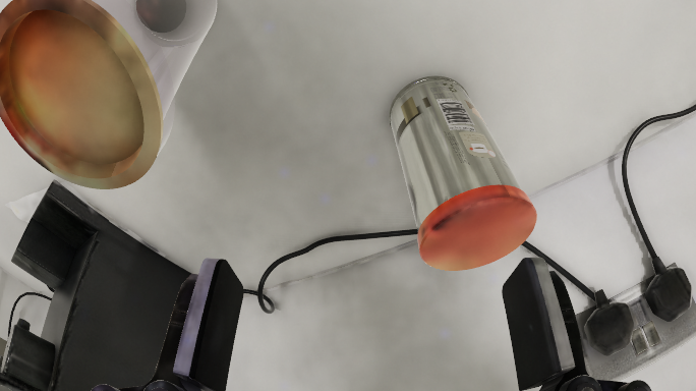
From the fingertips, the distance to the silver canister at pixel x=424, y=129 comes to 13.3 cm.
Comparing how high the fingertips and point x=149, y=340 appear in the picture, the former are higher.
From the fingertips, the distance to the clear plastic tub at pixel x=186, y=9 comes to 14.6 cm.
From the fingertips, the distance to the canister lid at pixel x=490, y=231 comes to 10.9 cm.
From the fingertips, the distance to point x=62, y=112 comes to 14.8 cm.
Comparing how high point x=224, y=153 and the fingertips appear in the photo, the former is higher.
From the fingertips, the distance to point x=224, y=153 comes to 23.6 cm.
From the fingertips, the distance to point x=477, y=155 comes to 11.3 cm.
